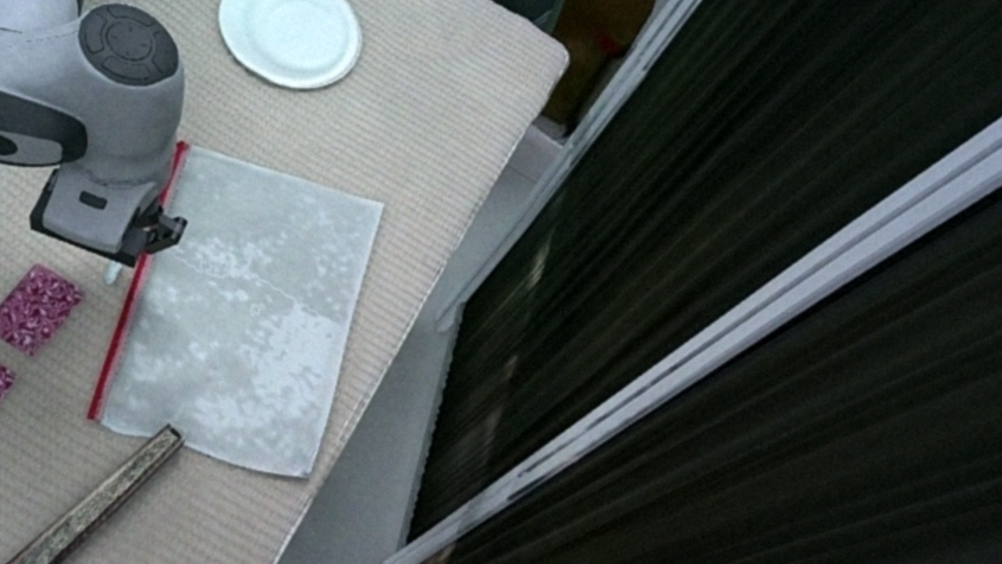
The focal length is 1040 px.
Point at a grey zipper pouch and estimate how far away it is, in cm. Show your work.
Position in the image: (248, 318)
Edge pixels: (132, 281), (344, 347)
Span in the image = sqrt((344 - 132)**2 + (347 - 281)**2) = 222 px
Physical span ~ 23.0 cm
Distance = focal length * physical span / span in the image = 1040 * 23.0 / 222 = 107.7 cm
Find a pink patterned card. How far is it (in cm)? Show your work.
Position in the image: (35, 305)
Edge pixels: (8, 342), (61, 276)
Span in the image = sqrt((61 - 8)**2 + (342 - 276)**2) = 85 px
Physical span ~ 8.4 cm
Distance = focal length * physical span / span in the image = 1040 * 8.4 / 85 = 102.8 cm
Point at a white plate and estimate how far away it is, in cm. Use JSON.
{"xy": [269, 18], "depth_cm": 125.6}
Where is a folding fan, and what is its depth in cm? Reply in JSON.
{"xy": [160, 449], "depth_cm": 100.1}
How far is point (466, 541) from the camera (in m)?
1.342
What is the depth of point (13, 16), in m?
0.761
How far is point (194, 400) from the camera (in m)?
1.053
